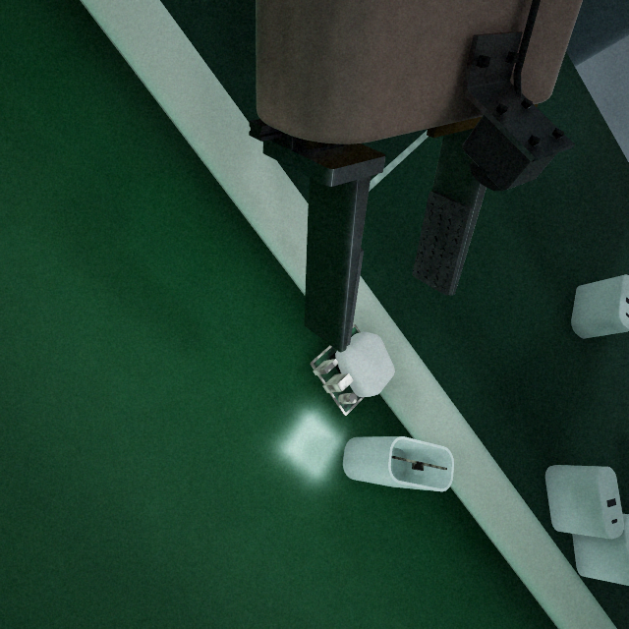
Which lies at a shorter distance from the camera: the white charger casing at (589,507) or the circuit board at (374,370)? the circuit board
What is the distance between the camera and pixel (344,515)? 32.4 centimetres
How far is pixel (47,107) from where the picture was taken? 27.5 centimetres
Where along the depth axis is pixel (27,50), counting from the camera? 27.5 centimetres
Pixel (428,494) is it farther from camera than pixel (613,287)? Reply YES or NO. NO
